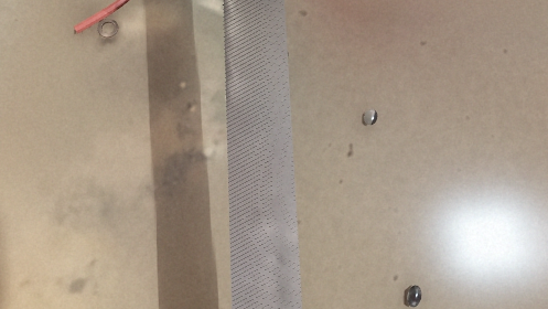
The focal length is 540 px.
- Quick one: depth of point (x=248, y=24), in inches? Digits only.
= 7.2
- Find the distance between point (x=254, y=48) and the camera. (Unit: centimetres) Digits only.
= 18.2
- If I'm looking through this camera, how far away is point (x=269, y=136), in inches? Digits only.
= 7.1
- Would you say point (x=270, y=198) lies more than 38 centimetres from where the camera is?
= No.
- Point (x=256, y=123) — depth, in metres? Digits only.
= 0.181
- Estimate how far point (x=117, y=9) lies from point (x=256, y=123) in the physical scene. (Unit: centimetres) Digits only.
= 11.7
